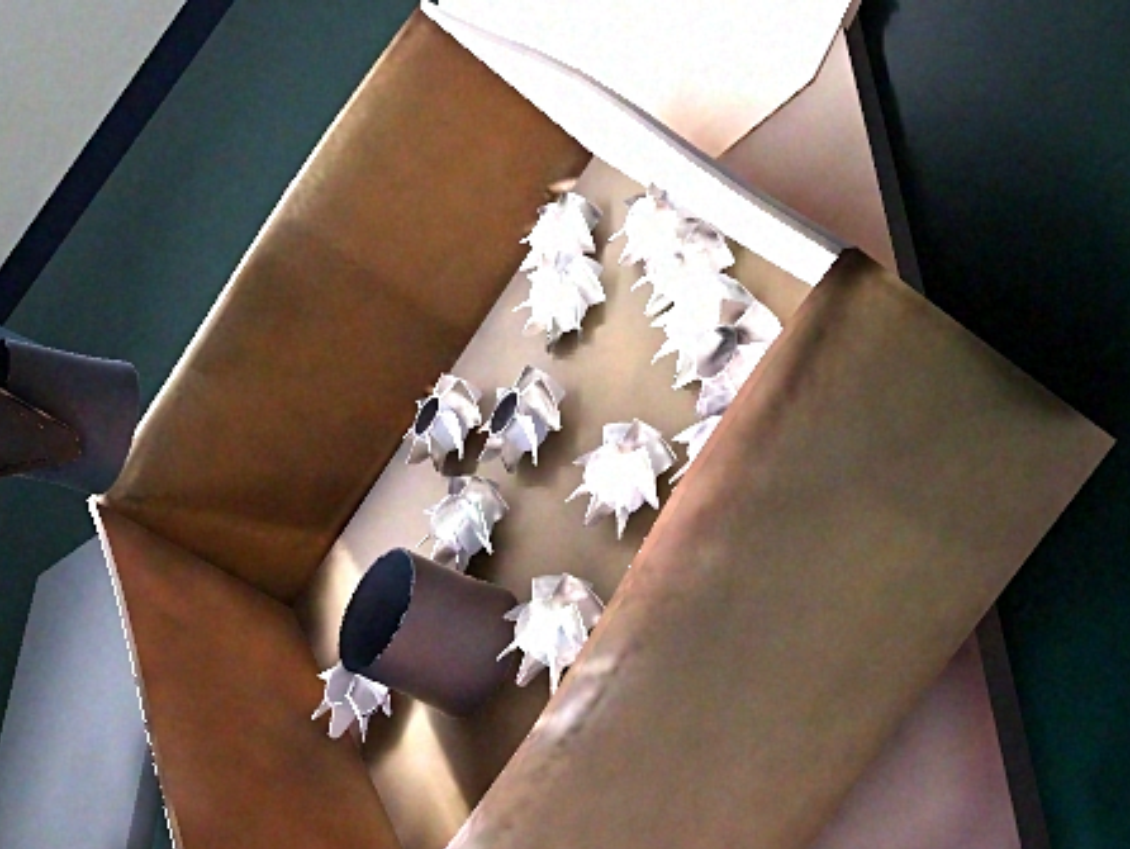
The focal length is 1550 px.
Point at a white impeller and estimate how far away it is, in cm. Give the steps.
Pixel: (551, 295)
Endpoints: (540, 331), (586, 256)
Apparent span = √((586 − 540)² + (331 − 256)²) = 88 px
Physical span ≈ 4.1 cm
Distance = focal length × physical span ÷ apparent span = 1550 × 4.1 ÷ 88 = 72.2 cm
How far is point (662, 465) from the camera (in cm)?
58.9
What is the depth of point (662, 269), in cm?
61.9
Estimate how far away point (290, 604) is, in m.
0.796
